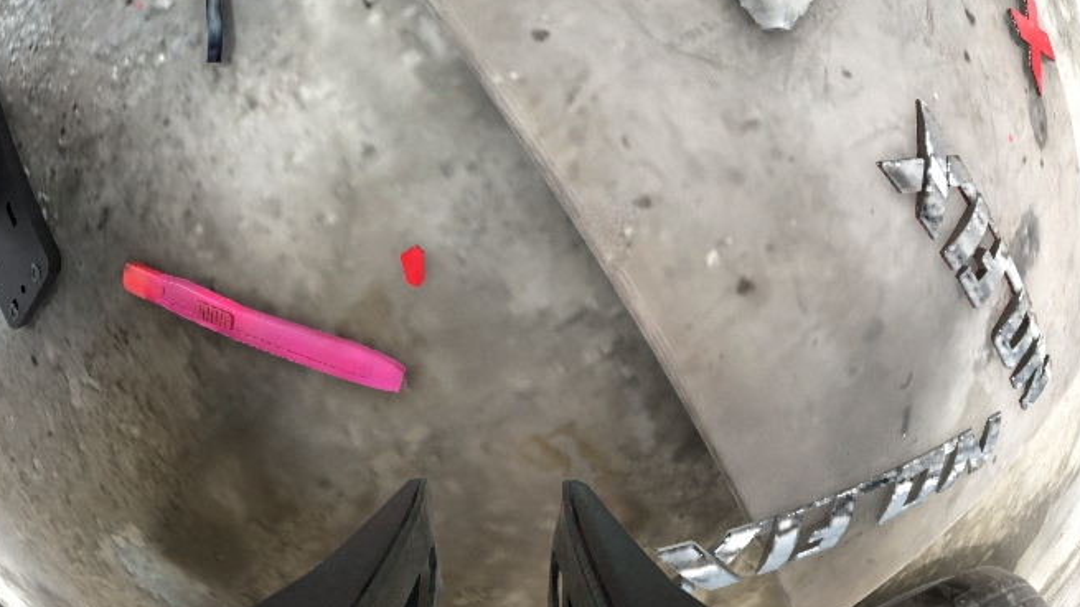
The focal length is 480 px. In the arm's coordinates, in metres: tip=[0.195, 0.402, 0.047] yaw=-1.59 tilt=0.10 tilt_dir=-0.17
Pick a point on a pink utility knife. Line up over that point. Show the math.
Pink utility knife: at (279, 340)
Going straight down, the gripper lands at: (495, 323)
Gap right in the picture ≈ -0.085 m
Gap up in the picture ≈ -0.007 m
Picture right, in the arm's axes = (cos(yaw), sin(yaw)) = (cos(-1.59), sin(-1.59)) = (-0.019, -1.000)
Picture up, in the arm's axes = (-sin(yaw), cos(yaw)) = (1.000, -0.019)
Move = gap right * picture right + gap up * picture up = -0.085 * (-0.019, -1.000) + (-0.007) * (1.000, -0.019) = (-0.005, 0.085) m
Target = tip + move = (0.195, 0.402) + (-0.005, 0.085) = (0.190, 0.487) m
Distance to move = sqrt((-0.005)^2 + 0.085^2) = 0.085 m
Already lined up (within 0.02 m)? 0.085 >= 0.02, so no
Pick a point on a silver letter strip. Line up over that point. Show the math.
Silver letter strip: at (996, 264)
Going straight down, the gripper lands at: (495, 323)
Gap right in the picture ≈ 0.219 m
Gap up in the picture ≈ 0.033 m
Picture right, in the arm's axes = (cos(yaw), sin(yaw)) = (cos(-1.59), sin(-1.59)) = (-0.019, -1.000)
Picture up, in the arm's axes = (-sin(yaw), cos(yaw)) = (1.000, -0.019)
Move = gap right * picture right + gap up * picture up = 0.219 * (-0.019, -1.000) + 0.033 * (1.000, -0.019) = (0.029, -0.220) m
Target = tip + move = (0.195, 0.402) + (0.029, -0.220) = (0.224, 0.182) m
Distance to move = sqrt(0.029^2 + (-0.220)^2) = 0.222 m
Already lined up (within 0.02 m)? 0.222 >= 0.02, so no
